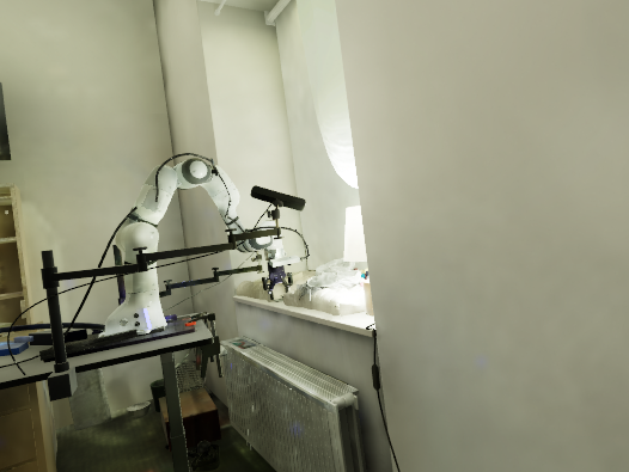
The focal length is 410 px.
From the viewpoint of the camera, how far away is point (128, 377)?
293.1 centimetres

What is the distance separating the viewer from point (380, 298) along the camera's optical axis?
3.769ft

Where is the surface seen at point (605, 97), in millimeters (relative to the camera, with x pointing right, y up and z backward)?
(444, 212, -614)

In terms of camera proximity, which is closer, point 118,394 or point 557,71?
point 557,71

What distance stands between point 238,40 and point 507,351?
2.189 meters

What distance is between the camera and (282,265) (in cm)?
186.7

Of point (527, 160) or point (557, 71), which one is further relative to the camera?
point (527, 160)

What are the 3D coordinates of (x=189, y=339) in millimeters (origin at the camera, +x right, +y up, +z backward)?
(-400, -334, -1352)

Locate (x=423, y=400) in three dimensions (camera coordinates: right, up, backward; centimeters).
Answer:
(27.7, -41.6, -104.7)

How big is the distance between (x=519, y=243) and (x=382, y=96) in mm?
511

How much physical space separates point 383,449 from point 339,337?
34.9 cm

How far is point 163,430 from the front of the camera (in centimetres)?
246.3

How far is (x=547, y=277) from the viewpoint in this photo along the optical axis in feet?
2.393

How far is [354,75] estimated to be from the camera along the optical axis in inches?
44.64

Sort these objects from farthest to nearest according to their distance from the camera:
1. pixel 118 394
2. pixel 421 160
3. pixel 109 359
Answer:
pixel 118 394 > pixel 109 359 > pixel 421 160

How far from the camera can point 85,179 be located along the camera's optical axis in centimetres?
285.2

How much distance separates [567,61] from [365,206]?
606 mm

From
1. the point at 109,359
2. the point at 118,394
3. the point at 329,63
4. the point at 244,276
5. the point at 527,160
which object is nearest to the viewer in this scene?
the point at 527,160

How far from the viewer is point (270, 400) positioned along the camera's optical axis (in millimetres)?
1627

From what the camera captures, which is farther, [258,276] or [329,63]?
[258,276]

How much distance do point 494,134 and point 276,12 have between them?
1967 mm

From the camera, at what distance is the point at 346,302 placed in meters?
1.384

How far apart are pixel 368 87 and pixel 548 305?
685 millimetres
